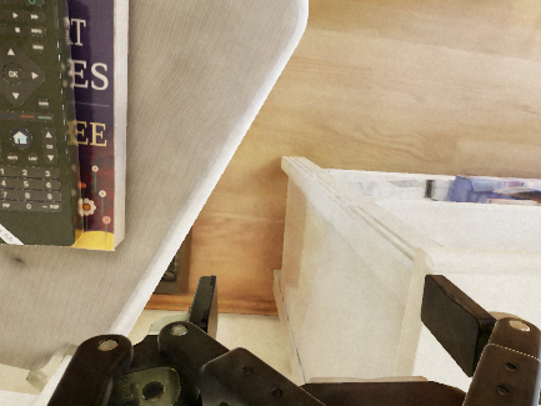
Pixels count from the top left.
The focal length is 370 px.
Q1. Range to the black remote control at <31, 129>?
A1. roughly 227 millimetres

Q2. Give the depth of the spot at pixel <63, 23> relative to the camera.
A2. roughly 221 millimetres

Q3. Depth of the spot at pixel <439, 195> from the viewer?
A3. roughly 691 millimetres

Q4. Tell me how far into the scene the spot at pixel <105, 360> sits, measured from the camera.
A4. roughly 91 millimetres

